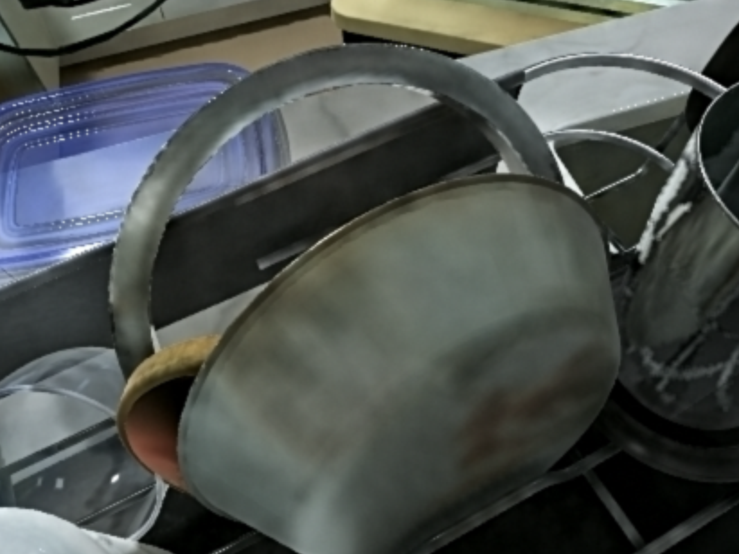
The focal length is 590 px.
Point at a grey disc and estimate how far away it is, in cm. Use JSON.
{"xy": [448, 294], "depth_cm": 12.4}
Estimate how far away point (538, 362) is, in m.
0.136
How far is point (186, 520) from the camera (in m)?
0.251
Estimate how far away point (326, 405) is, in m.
0.123
